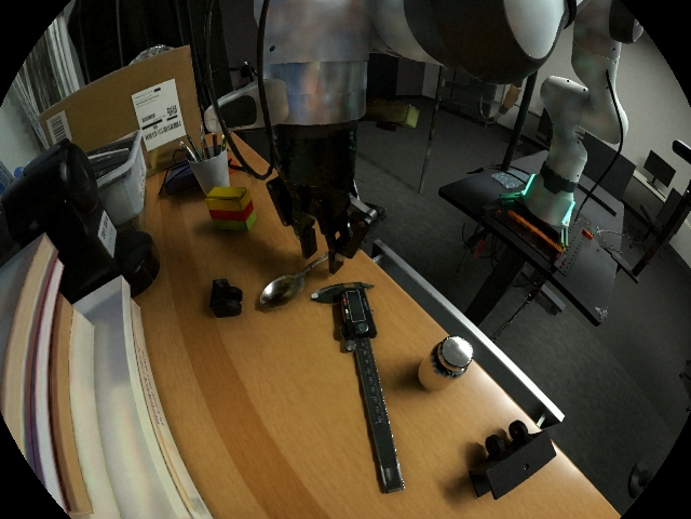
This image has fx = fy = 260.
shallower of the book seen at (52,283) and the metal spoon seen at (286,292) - The book.
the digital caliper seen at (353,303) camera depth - 28.0 centimeters.
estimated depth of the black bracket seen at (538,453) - 13.8 centimeters.
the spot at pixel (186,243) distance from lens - 36.2 centimeters.
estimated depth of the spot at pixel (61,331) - 12.5 centimeters.
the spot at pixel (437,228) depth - 186.6 centimeters.
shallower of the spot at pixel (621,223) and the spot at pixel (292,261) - The spot at pixel (292,261).
